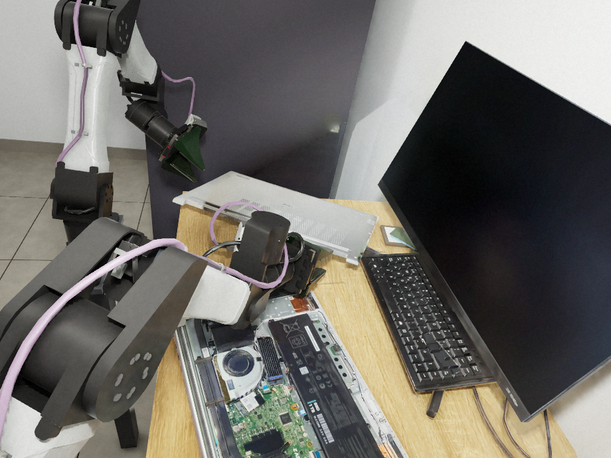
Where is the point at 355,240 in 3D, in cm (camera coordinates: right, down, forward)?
(10.2, 2.4, 82.4)

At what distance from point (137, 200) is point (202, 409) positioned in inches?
70.73

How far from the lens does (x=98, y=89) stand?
66.1 cm

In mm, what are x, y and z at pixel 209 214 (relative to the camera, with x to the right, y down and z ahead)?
(-211, -33, 900)

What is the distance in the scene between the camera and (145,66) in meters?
0.833

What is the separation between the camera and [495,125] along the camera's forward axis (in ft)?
2.065

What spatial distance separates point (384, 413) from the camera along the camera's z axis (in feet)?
1.930

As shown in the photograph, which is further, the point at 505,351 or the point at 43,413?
the point at 505,351

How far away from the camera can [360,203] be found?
103.9 cm

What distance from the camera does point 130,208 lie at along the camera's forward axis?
2.075m

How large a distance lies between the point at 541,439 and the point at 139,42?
96.8 cm

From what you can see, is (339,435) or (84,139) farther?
(84,139)

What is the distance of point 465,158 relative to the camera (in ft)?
2.213

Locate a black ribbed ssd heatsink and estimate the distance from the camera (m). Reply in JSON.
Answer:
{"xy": [273, 372], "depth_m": 0.592}

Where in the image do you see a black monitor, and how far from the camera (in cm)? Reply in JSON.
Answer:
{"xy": [559, 190], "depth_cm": 51.3}

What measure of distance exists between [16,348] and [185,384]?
0.335 meters

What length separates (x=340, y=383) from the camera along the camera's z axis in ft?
1.953

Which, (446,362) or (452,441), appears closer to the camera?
(452,441)

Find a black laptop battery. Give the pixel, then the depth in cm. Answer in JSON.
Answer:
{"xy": [352, 447], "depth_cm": 52.4}

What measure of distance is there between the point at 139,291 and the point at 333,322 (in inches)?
18.60
